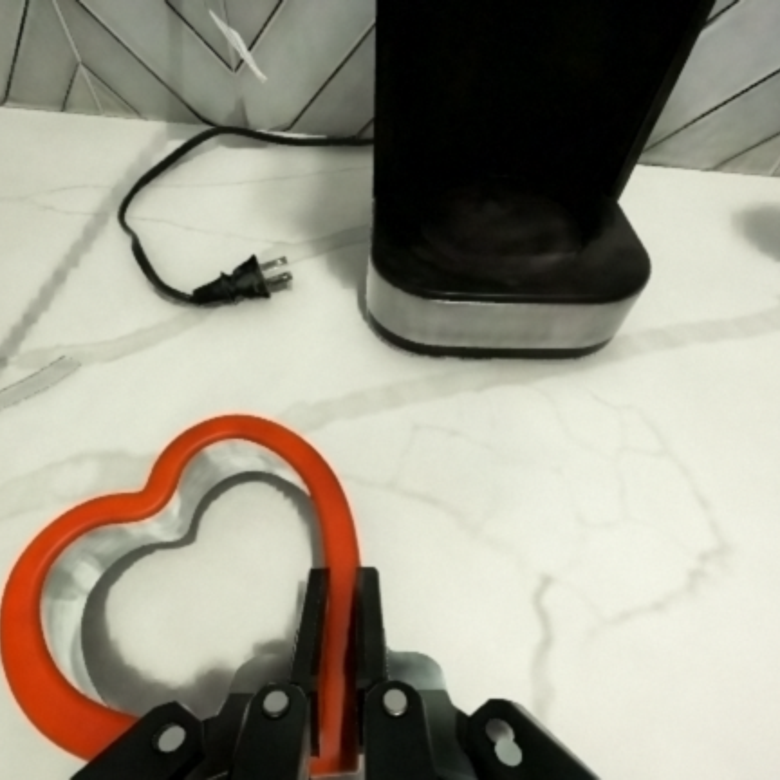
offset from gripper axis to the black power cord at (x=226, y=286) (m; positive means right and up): (-0.07, 0.08)
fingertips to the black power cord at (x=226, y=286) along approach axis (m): 0.16
